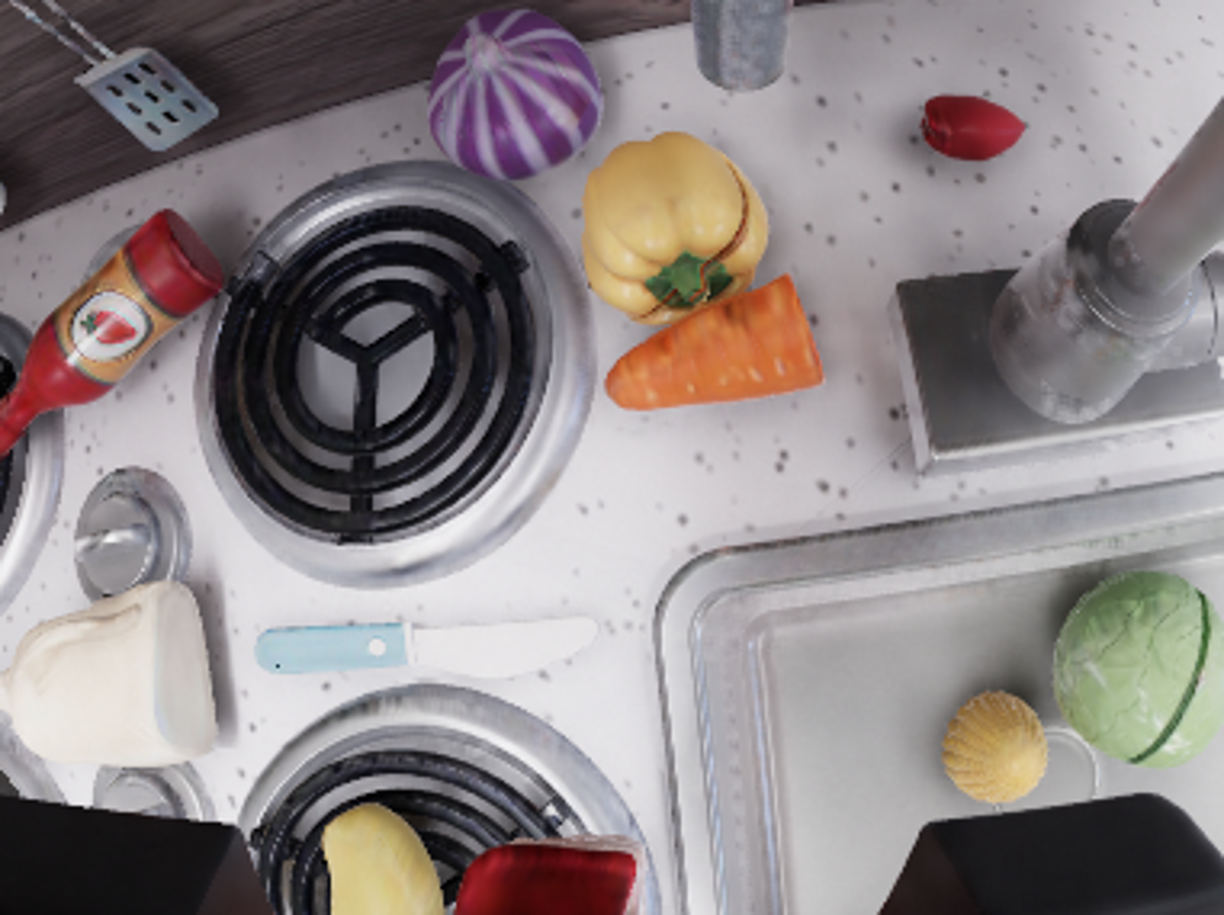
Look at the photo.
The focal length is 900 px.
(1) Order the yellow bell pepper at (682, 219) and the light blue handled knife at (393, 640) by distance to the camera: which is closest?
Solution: The yellow bell pepper, it seems.
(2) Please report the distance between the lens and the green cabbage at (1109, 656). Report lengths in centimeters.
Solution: Roughly 22.9 centimeters.
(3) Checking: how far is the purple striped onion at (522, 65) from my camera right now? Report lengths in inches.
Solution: Close to 9.0 inches.
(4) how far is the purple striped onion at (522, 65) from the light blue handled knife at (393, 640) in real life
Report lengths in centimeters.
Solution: My estimate is 16.7 centimeters.
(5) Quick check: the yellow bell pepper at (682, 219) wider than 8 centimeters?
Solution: no
